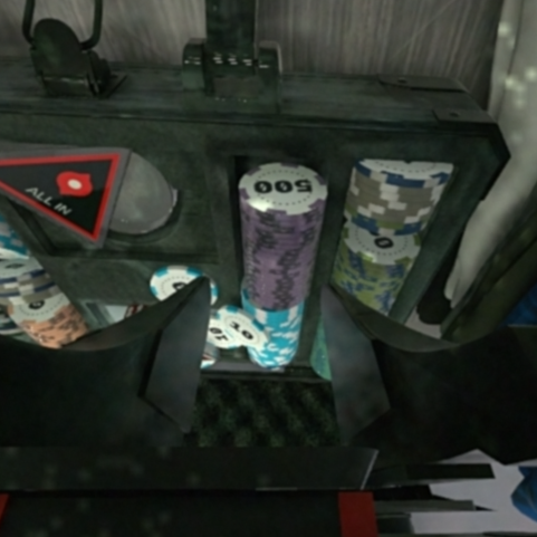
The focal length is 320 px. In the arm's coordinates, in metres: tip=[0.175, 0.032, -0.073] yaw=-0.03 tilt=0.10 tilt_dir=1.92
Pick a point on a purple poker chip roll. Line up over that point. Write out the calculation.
Purple poker chip roll: at (272, 268)
Spot straight below the gripper: (270, 257)
Gap right in the image ≈ 0.001 m
Gap up in the image ≈ -0.008 m
Image right, in the arm's axes = (cos(yaw), sin(yaw)) = (cos(-0.03), sin(-0.03)) = (1.000, -0.030)
Image up, in the arm's axes = (-sin(yaw), cos(yaw)) = (0.030, 1.000)
Move = gap right × image right + gap up × image up = 0.001 × (1.000, -0.030) + (-0.008) × (0.030, 1.000) = (0.001, -0.008) m
Goal = tip + move = (0.175, 0.032) + (0.001, -0.008) = (0.176, 0.024) m
Length of the move = √(0.001² + (-0.008)²) = 0.008 m
Lined up before the move (within 0.02 m)? 0.008 < 0.02, so yes
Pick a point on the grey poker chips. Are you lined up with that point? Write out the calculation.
Grey poker chips: at (393, 200)
Spot straight below the gripper: (270, 257)
Gap right in the image ≈ 0.047 m
Gap up in the image ≈ 0.033 m
Image right, in the arm's axes = (cos(yaw), sin(yaw)) = (cos(-0.03), sin(-0.03)) = (1.000, -0.030)
Image up, in the arm's axes = (-sin(yaw), cos(yaw)) = (0.030, 1.000)
Move = gap right × image right + gap up × image up = 0.047 × (1.000, -0.030) + 0.033 × (0.030, 1.000) = (0.048, 0.032) m
Goal = tip + move = (0.175, 0.032) + (0.048, 0.032) = (0.223, 0.064) m
Length of the move = √(0.048² + 0.032²) = 0.058 m
Lined up (within 0.02 m)? 0.058 ≥ 0.02, so no
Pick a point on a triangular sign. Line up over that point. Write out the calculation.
Triangular sign: at (74, 176)
Spot straight below the gripper: (270, 257)
Gap right in the image ≈ -0.086 m
Gap up in the image ≈ 0.026 m
Image right, in the arm's axes = (cos(yaw), sin(yaw)) = (cos(-0.03), sin(-0.03)) = (1.000, -0.030)
Image up, in the arm's axes = (-sin(yaw), cos(yaw)) = (0.030, 1.000)
Move = gap right × image right + gap up × image up = -0.086 × (1.000, -0.030) + 0.026 × (0.030, 1.000) = (-0.085, 0.029) m
Goal = tip + move = (0.175, 0.032) + (-0.085, 0.029) = (0.090, 0.061) m
Length of the move = √((-0.085)² + 0.029²) = 0.090 m
Lined up before the move (within 0.02 m)? 0.090 ≥ 0.02, so no
